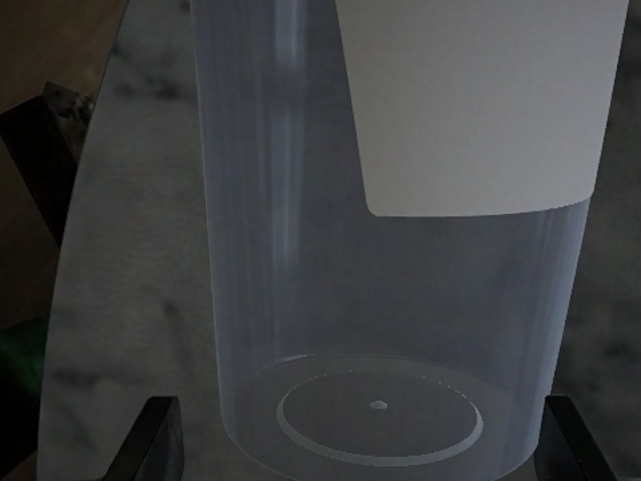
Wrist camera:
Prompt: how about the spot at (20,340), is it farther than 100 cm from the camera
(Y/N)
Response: N

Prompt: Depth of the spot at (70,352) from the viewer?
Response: 22.1 cm

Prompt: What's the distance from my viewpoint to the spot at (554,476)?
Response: 13.6 cm

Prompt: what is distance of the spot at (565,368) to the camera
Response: 21.4 cm

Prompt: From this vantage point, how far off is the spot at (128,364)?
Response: 22.1 cm

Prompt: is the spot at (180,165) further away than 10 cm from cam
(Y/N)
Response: Y

